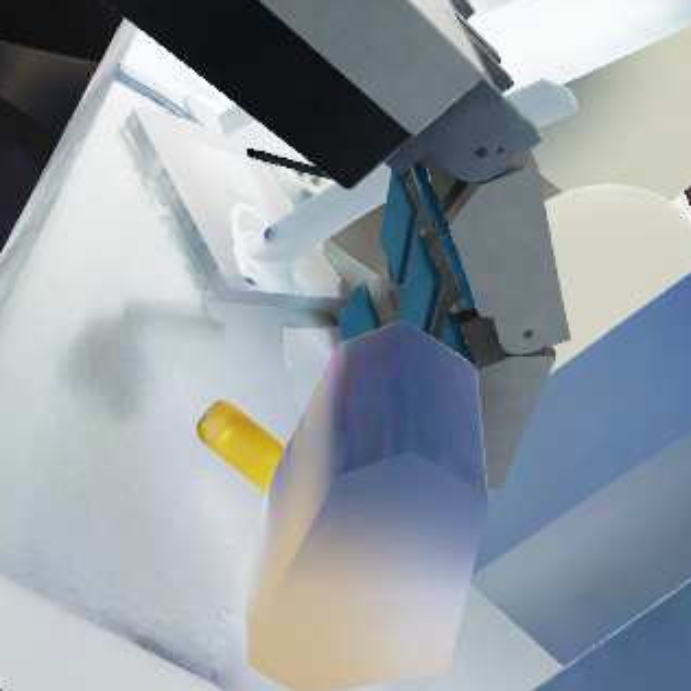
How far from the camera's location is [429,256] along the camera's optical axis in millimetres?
341

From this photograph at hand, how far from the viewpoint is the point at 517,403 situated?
322 mm

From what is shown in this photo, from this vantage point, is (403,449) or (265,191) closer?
(403,449)

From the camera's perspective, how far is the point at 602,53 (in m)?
0.423

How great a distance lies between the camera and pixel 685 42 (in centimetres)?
47.3

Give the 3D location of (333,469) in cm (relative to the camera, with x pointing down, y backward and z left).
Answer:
(3.1, -28.8, 0.3)

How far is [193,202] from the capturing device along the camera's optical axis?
18.10 inches

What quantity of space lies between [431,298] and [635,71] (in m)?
0.196

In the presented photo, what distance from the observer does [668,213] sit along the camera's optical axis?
1.537 ft

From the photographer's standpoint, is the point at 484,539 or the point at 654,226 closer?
the point at 484,539

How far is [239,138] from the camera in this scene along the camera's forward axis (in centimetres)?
43.2

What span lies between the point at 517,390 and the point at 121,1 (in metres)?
0.156

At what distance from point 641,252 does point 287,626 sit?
0.234m

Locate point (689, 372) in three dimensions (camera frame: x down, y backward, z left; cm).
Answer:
(0.9, -36.1, -10.7)

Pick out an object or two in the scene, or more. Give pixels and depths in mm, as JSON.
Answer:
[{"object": "flat rectangular slab", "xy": [237, 186], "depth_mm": 494}]

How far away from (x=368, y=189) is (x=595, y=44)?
0.309ft

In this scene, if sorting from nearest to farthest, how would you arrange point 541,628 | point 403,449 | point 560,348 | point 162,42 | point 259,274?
1. point 162,42
2. point 403,449
3. point 541,628
4. point 259,274
5. point 560,348

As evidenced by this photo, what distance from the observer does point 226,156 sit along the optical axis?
50.6 cm
